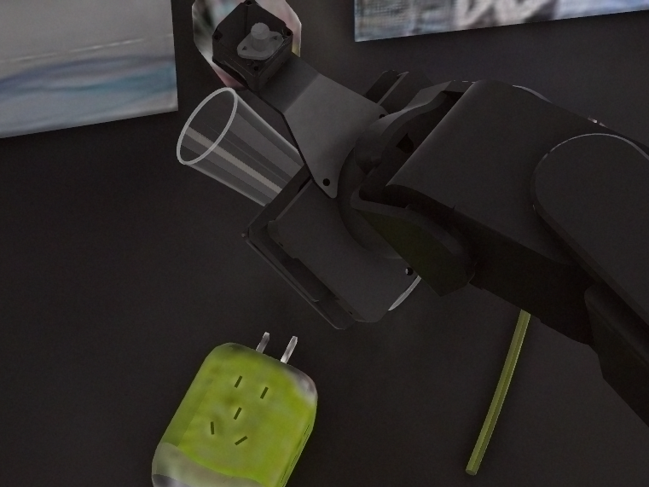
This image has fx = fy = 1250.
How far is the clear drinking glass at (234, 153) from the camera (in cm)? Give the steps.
Physical size ≈ 4.0 cm
Opposite edges: (212, 177), (265, 121)
Apparent size = sqrt((265 - 212)^2 + (177 - 121)^2) = 77 px
Distance from the camera = focal length * physical size / apparent size = 1250 * 4.0 / 77 = 64.9 cm
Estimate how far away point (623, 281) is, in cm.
40.8
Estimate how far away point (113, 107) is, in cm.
67.0
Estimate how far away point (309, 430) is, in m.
0.59
